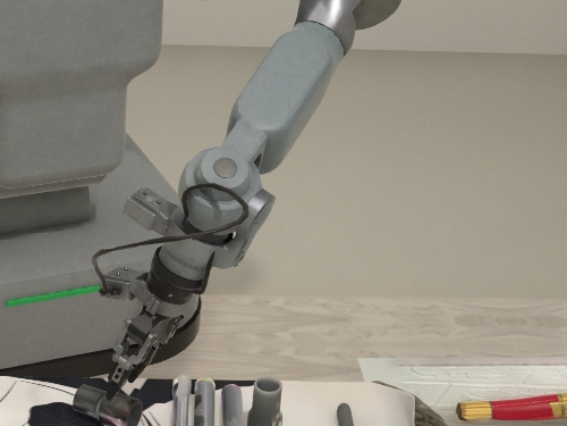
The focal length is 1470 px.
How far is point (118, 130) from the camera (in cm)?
210.5
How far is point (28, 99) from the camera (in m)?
2.014
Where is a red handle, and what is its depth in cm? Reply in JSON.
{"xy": [464, 412], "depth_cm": 237.6}
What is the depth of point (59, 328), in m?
2.269
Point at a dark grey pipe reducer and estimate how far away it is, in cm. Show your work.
Position in the image: (129, 416)
Endpoints: (74, 396), (140, 418)
Apparent size = √((140 − 74)² + (418 − 396)²) = 70 px
True size ≈ 8.7 cm
Distance from the camera = focal length × true size ÷ apparent size = 1470 × 8.7 ÷ 70 = 182.7 cm
